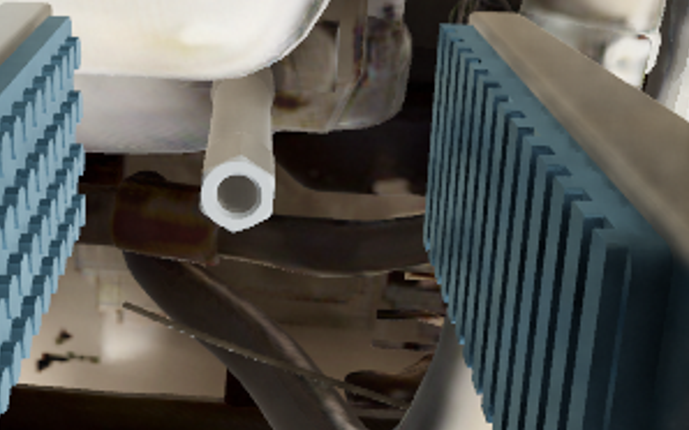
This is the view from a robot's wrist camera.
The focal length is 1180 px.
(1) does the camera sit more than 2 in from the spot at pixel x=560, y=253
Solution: yes
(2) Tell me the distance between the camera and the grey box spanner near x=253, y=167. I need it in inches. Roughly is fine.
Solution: 7 in.
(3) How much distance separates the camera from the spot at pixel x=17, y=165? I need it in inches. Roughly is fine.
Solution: It's about 3 in away.
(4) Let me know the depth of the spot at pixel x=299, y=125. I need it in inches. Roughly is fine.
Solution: It's about 11 in away.
